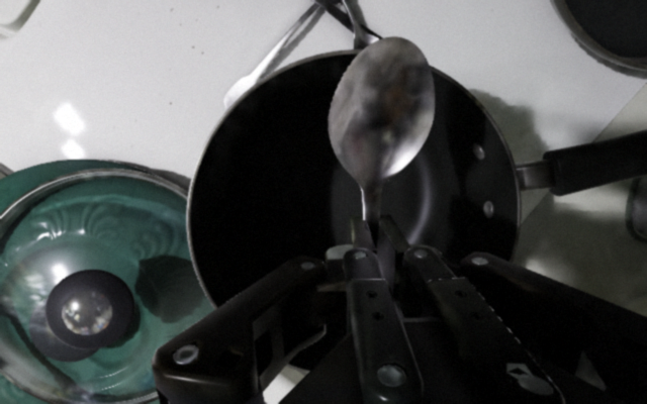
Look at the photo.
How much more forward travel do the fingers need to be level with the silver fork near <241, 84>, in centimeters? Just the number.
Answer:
15.9
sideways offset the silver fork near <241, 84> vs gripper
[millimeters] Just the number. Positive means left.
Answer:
+77
